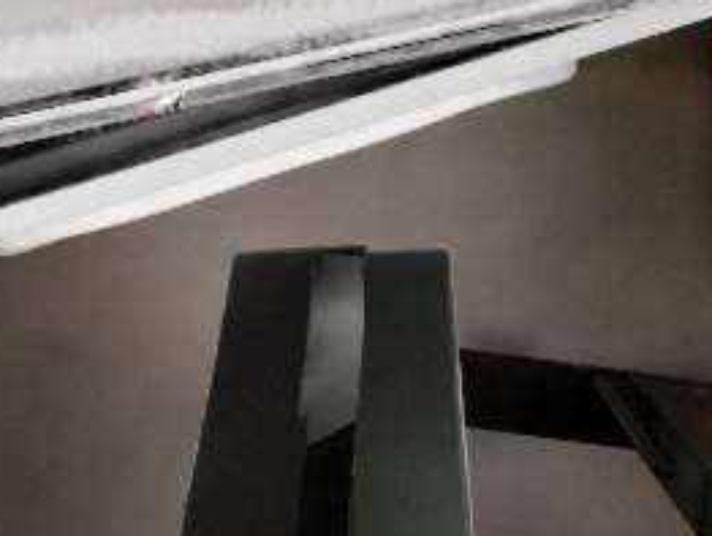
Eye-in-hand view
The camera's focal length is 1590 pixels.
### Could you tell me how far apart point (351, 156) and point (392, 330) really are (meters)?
1.51 metres

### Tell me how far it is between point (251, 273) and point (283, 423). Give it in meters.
0.01 metres

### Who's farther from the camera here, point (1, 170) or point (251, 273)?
point (1, 170)

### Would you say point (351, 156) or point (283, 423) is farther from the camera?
point (351, 156)

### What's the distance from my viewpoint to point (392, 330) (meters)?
0.07 metres

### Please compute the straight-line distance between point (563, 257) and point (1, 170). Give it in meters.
0.92 metres

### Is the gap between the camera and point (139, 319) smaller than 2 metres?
yes

